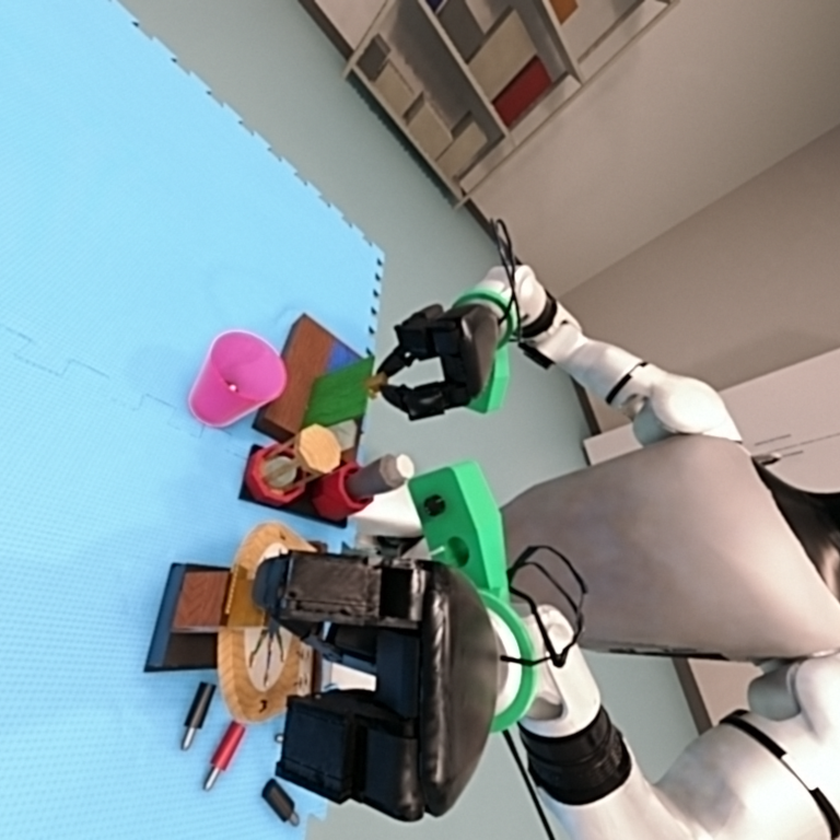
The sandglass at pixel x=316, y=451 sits 0.333 metres from the camera.
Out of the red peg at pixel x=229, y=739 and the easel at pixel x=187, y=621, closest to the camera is the easel.
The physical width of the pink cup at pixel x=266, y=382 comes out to 0.068 metres.
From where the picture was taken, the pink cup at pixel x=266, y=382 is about 0.381 metres away.
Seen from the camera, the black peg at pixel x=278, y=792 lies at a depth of 0.286 metres.
